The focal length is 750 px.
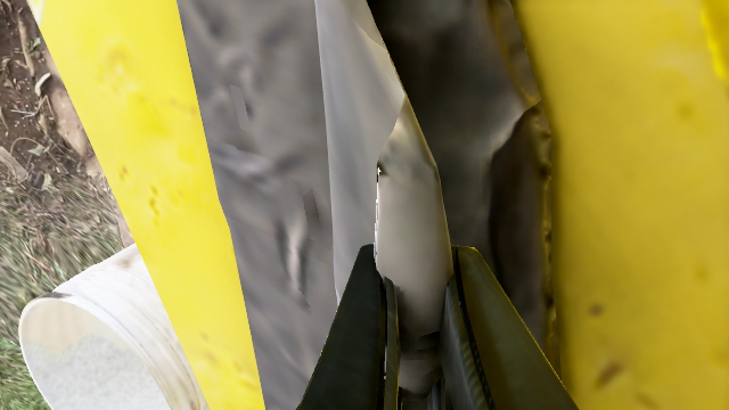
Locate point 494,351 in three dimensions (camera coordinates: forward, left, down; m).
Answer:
(0.078, -0.014, 0.015)

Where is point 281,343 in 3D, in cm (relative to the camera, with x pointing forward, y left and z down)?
(19.0, 2.1, 3.5)

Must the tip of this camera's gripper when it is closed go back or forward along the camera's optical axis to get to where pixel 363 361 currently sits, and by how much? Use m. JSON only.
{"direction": "back", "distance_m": 0.028}

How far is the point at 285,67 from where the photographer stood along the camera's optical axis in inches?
5.76

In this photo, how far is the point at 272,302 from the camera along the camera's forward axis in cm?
18.5

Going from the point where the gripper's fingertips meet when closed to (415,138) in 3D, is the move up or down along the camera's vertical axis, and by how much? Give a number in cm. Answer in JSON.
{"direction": "up", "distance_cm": 1.9}

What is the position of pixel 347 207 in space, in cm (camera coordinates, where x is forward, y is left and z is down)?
(13.3, 0.3, 0.1)

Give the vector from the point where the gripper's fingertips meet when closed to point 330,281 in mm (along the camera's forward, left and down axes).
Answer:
(57, 14, 6)

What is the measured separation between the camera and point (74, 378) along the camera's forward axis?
3.975ft

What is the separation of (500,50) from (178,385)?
0.96 metres

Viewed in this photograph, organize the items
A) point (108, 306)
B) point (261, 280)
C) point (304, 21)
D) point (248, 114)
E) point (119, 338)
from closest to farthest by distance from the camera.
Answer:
1. point (304, 21)
2. point (248, 114)
3. point (261, 280)
4. point (108, 306)
5. point (119, 338)

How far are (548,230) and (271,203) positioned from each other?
61mm

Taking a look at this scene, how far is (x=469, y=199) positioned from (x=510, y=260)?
0.051ft

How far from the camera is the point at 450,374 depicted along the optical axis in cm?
8.5

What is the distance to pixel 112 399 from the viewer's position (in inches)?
48.61

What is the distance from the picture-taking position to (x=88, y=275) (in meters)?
1.09

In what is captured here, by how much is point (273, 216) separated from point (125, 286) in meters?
0.94

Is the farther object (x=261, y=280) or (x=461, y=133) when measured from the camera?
(x=261, y=280)

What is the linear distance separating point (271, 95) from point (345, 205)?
33 millimetres

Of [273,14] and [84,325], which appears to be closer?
[273,14]

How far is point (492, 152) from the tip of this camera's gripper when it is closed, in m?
0.05

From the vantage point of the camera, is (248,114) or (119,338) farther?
(119,338)

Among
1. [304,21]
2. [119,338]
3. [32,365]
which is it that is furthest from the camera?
[119,338]

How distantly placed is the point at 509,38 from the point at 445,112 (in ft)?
0.06

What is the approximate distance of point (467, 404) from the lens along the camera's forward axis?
7.3cm

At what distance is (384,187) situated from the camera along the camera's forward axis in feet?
0.31

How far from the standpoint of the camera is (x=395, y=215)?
92 millimetres
